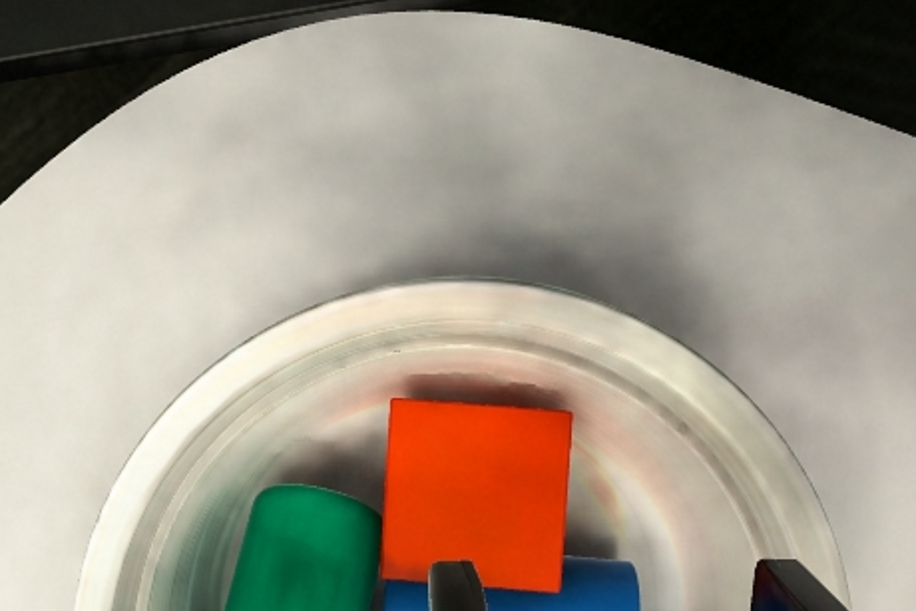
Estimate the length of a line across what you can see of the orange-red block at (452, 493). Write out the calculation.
Real size ≈ 4.0 cm
Endpoints: (384, 488), (567, 502)
Apparent size = √((567 − 384)² + (502 − 488)²) = 184 px
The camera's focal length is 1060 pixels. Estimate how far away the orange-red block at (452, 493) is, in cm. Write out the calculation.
Distance from the camera = focal length × real size ÷ apparent size = 1060 × 4.0 ÷ 184 = 23.0 cm
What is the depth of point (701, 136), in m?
0.255
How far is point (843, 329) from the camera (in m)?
0.260
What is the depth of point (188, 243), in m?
0.260
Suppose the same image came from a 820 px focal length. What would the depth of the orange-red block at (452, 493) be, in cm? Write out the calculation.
Distance from the camera = focal length × real size ÷ apparent size = 820 × 4.0 ÷ 184 = 17.8 cm
